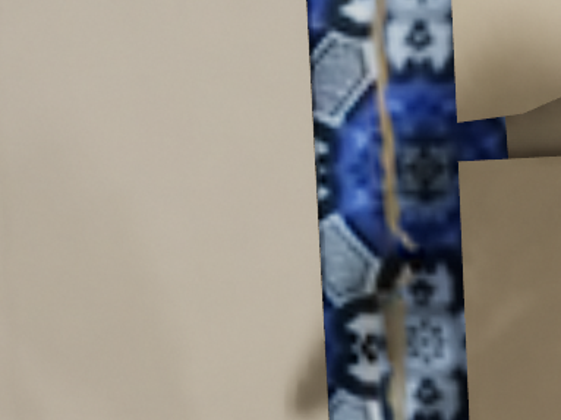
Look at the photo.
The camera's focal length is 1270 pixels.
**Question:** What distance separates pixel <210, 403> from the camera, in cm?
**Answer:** 28 cm

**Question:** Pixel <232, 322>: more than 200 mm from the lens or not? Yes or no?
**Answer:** Yes

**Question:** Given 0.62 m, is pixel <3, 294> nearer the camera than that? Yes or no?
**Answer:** Yes

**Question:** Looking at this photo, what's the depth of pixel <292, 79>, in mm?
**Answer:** 267 mm

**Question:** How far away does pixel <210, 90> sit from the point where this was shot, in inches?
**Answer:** 11 in

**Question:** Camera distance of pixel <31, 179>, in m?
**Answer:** 0.28 m

